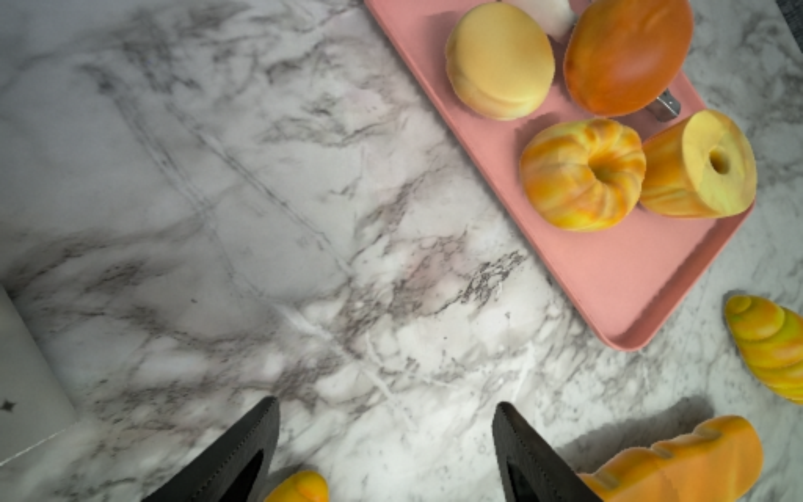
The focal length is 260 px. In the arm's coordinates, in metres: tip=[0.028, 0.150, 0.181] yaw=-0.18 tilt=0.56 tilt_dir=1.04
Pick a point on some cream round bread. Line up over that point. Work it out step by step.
Cream round bread: at (508, 77)
Where the gripper would land: (364, 350)
Error right in the picture ~ 0.085 m
Error up in the picture ~ 0.186 m
Picture right, in the arm's axes = (cos(yaw), sin(yaw)) = (cos(-0.18), sin(-0.18)) = (0.984, -0.179)
Picture up, in the arm's axes = (-sin(yaw), cos(yaw)) = (0.179, 0.984)
Move = error right * picture right + error up * picture up = 0.085 * (0.984, -0.179) + 0.186 * (0.179, 0.984) = (0.117, 0.168) m
Target = tip + move = (0.028, 0.150) + (0.117, 0.168) = (0.145, 0.318) m
Distance to move = sqrt(0.117**2 + 0.168**2) = 0.205 m
Lined up before the move (within 0.02 m)? 0.205 >= 0.02, so no
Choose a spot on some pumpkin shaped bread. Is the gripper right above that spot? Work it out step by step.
Pumpkin shaped bread: at (576, 163)
Where the gripper would land: (364, 350)
Error right in the picture ~ 0.140 m
Error up in the picture ~ 0.133 m
Picture right, in the arm's axes = (cos(yaw), sin(yaw)) = (cos(-0.18), sin(-0.18)) = (0.984, -0.179)
Picture up, in the arm's axes = (-sin(yaw), cos(yaw)) = (0.179, 0.984)
Move = error right * picture right + error up * picture up = 0.140 * (0.984, -0.179) + 0.133 * (0.179, 0.984) = (0.162, 0.106) m
Target = tip + move = (0.028, 0.150) + (0.162, 0.106) = (0.190, 0.256) m
Distance to move = sqrt(0.162**2 + 0.106**2) = 0.194 m
Lined up (within 0.02 m)? 0.194 >= 0.02, so no
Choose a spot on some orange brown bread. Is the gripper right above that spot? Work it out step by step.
Orange brown bread: at (640, 57)
Where the gripper would land: (364, 350)
Error right in the picture ~ 0.191 m
Error up in the picture ~ 0.220 m
Picture right, in the arm's axes = (cos(yaw), sin(yaw)) = (cos(-0.18), sin(-0.18)) = (0.984, -0.179)
Picture up, in the arm's axes = (-sin(yaw), cos(yaw)) = (0.179, 0.984)
Move = error right * picture right + error up * picture up = 0.191 * (0.984, -0.179) + 0.220 * (0.179, 0.984) = (0.227, 0.182) m
Target = tip + move = (0.028, 0.150) + (0.227, 0.182) = (0.255, 0.332) m
Distance to move = sqrt(0.227**2 + 0.182**2) = 0.291 m
Lined up (within 0.02 m)? 0.291 >= 0.02, so no
